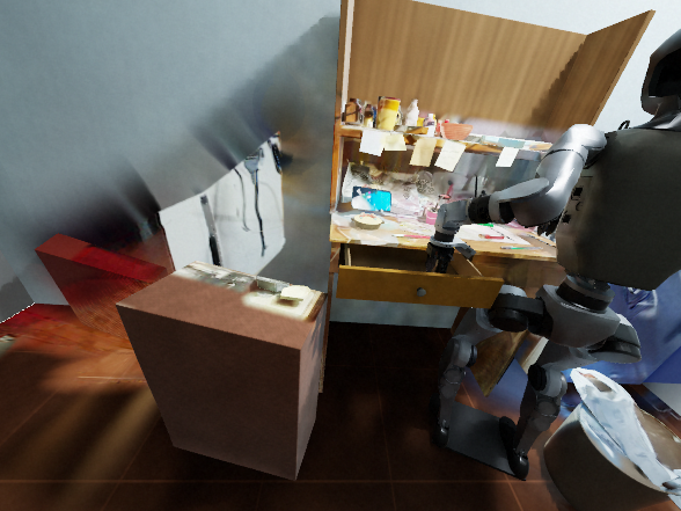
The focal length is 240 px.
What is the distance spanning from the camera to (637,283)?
437 millimetres

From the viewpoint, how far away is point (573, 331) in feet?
1.68

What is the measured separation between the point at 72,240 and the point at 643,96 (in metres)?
1.90

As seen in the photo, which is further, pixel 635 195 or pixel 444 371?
pixel 444 371

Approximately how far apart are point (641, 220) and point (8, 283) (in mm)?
2311

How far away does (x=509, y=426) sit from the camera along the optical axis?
932 millimetres

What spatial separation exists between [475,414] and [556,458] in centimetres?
26.3

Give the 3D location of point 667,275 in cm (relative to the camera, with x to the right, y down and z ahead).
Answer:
(62.7, 3.6, 41.7)

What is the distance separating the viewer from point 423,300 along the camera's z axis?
0.61 m

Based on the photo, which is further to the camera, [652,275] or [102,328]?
[102,328]

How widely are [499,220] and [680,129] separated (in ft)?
1.02

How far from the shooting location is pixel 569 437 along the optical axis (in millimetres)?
785

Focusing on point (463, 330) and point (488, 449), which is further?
point (488, 449)

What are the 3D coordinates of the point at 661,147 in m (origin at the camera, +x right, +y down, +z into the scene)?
(0.557, -0.187, 0.372)

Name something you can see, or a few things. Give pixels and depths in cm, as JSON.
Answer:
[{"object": "containers", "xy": [356, 108], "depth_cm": 66.7}, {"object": "bucket", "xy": [586, 459], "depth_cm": 71.5}]

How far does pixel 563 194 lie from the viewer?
14.49 inches

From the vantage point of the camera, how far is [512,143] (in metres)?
0.71

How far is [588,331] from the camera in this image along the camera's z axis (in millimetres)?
500
